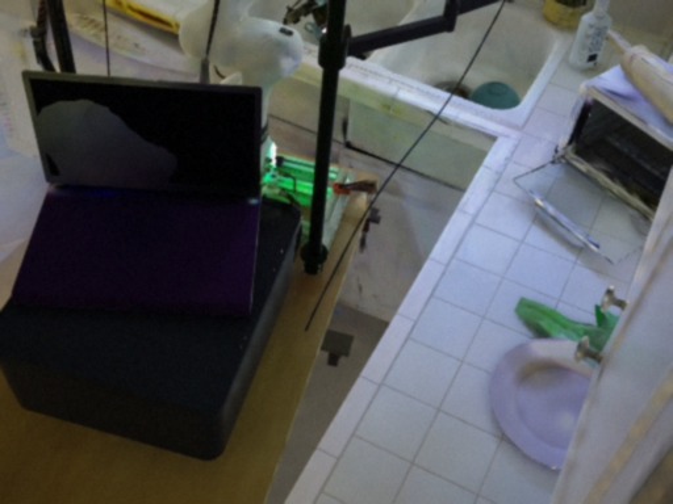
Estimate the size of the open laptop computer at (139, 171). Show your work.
Physical size ~ 38.8 cm
Edge pixels: (132, 309), (144, 79)
Size in the image = sqrt((144 - 132)**2 + (309 - 79)**2) = 230 px
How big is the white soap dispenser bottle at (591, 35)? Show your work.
Physical size ~ 14.0 cm
Edge pixels: (581, 69), (597, 16)
Size in the image = sqrt((597 - 581)**2 + (69 - 16)**2) = 55 px
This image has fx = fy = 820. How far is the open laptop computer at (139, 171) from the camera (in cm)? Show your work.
Distance = focal length * physical size / size in the image = 820 * 38.8 / 230 = 138.3 cm
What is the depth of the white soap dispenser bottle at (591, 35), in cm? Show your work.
Distance = focal length * physical size / size in the image = 820 * 14.0 / 55 = 208.7 cm
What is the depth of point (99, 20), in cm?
224.3
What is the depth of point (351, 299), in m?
2.520
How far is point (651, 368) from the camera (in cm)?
48.3
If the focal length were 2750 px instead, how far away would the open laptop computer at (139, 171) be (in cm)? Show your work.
Distance = focal length * physical size / size in the image = 2750 * 38.8 / 230 = 463.9 cm
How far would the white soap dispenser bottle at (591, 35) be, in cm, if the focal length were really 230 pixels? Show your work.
Distance = focal length * physical size / size in the image = 230 * 14.0 / 55 = 58.5 cm
